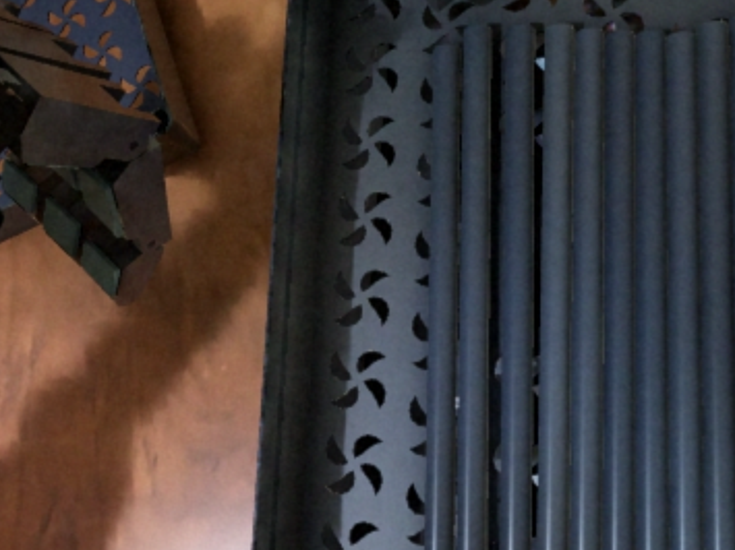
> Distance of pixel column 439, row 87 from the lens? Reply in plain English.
37.5 cm or so.
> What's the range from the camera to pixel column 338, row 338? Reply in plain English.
Pixel column 338, row 338 sits about 38.0 cm away.
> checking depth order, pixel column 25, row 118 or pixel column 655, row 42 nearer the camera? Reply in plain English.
Pixel column 25, row 118 is closer.
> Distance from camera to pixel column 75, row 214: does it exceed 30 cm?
Yes.
